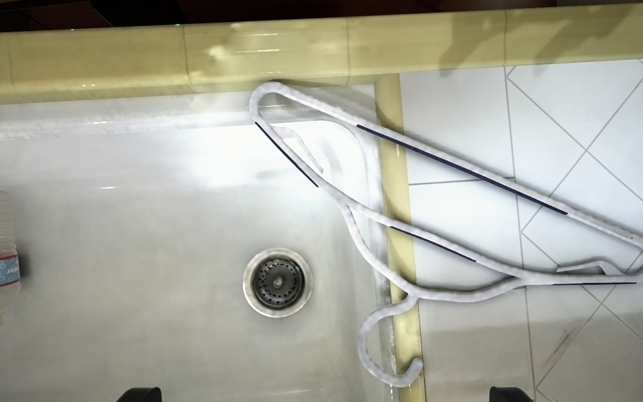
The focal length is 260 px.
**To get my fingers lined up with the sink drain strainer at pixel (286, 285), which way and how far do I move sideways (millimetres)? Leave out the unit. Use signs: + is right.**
-61

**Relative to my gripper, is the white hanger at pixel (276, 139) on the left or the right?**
left

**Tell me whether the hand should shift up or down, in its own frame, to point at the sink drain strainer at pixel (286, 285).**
down

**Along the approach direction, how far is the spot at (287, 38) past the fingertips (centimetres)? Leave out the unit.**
18

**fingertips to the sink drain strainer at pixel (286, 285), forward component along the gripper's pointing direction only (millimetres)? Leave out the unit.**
359

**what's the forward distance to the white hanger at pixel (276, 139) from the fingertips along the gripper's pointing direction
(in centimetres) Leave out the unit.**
17

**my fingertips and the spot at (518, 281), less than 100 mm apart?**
no

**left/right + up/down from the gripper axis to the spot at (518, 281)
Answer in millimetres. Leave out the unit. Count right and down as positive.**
188, 32

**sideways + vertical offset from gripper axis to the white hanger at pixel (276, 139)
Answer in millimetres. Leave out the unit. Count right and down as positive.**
-43, -103

